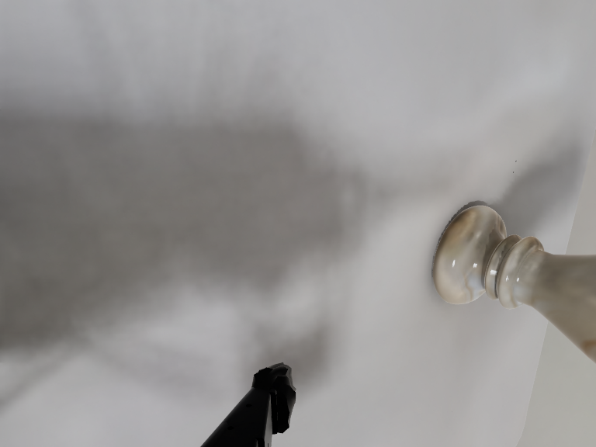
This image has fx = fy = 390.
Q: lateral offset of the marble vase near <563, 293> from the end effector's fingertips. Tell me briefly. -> Roughly 0.13 m to the right.
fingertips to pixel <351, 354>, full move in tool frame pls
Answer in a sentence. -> It's 0.02 m to the right, 0.05 m down and 0.09 m forward.
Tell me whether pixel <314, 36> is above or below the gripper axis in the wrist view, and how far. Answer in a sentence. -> Nudge it 0.12 m up.
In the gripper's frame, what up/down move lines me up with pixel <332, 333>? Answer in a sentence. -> Shift 0.03 m down.
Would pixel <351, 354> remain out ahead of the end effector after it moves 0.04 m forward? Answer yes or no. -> yes
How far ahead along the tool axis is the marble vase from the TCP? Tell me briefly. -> 0.08 m from the fingertips.
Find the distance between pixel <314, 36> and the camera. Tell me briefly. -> 0.16 m, roughly.
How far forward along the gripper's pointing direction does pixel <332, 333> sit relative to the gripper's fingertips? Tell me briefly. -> Close to 0.08 m.
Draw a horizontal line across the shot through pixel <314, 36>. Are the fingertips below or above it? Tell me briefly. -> In the shot, the fingertips are below pixel <314, 36>.
